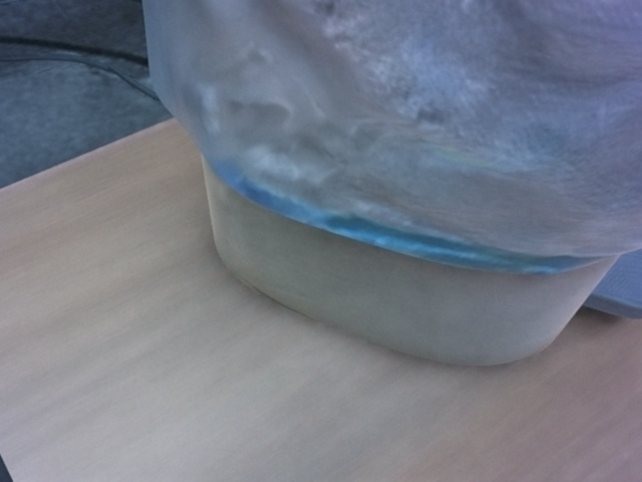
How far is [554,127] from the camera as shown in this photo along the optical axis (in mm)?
173

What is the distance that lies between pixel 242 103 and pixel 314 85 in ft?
0.102

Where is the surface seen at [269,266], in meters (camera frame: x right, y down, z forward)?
(-0.022, 0.011, 0.323)

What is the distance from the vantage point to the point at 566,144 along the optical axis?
17.5 cm

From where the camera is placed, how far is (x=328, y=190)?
0.231 m

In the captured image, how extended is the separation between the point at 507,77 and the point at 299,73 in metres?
0.057

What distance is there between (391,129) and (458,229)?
4.3cm

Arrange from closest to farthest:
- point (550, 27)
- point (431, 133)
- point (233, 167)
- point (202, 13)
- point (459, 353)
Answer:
point (550, 27) < point (431, 133) < point (202, 13) < point (233, 167) < point (459, 353)

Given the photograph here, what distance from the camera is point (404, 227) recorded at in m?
0.233

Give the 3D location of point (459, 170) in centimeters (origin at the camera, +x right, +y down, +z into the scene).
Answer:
(3.6, -1.8, 19.9)

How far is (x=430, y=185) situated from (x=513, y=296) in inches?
3.70

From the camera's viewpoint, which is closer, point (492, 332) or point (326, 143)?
point (326, 143)

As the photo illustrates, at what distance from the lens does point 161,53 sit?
244 mm

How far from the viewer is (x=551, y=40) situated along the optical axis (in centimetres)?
15.9

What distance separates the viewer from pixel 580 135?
174 mm

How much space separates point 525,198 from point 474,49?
0.147 ft

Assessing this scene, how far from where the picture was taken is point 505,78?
0.170 metres

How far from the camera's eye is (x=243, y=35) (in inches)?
7.92

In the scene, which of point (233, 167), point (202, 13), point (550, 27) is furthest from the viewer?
point (233, 167)

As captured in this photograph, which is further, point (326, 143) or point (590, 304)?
point (590, 304)

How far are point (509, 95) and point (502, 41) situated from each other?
0.013 metres

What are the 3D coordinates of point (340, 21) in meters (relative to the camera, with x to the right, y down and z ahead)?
(0.004, -0.049, 0.171)

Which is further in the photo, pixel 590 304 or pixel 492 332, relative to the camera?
pixel 590 304
